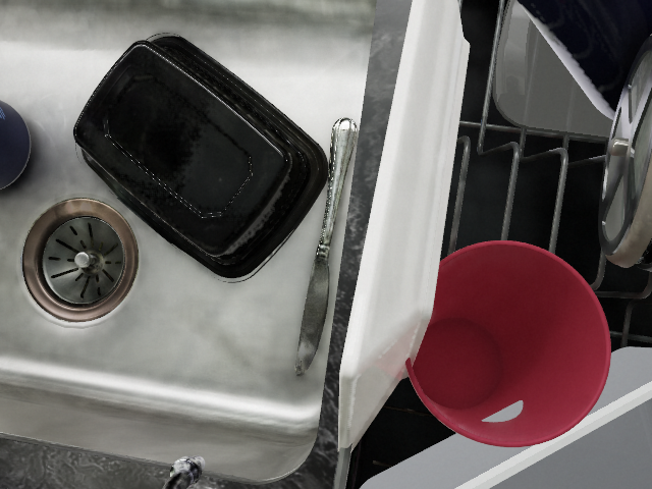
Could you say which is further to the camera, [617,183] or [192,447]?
[192,447]

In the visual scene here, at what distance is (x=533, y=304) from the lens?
0.983 ft

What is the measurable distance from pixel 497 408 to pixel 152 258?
38.8 cm

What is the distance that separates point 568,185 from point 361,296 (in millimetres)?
276

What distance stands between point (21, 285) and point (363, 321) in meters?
0.550

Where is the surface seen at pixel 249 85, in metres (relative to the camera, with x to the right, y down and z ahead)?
(-0.070, -0.144, 0.612)

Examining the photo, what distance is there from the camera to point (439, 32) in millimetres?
235

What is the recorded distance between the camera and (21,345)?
2.070ft

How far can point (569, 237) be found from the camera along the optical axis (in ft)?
1.344

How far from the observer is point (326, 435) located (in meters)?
0.439

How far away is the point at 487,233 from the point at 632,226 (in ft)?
0.614

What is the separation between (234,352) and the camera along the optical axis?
1.969 feet

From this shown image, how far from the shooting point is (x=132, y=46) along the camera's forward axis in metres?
0.575

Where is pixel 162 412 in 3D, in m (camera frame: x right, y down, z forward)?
(-0.142, 0.146, 0.590)

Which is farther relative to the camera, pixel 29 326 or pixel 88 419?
pixel 29 326

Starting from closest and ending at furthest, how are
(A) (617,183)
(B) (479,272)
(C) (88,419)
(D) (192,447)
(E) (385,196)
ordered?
(E) (385,196) < (A) (617,183) < (B) (479,272) < (D) (192,447) < (C) (88,419)

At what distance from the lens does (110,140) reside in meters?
0.577
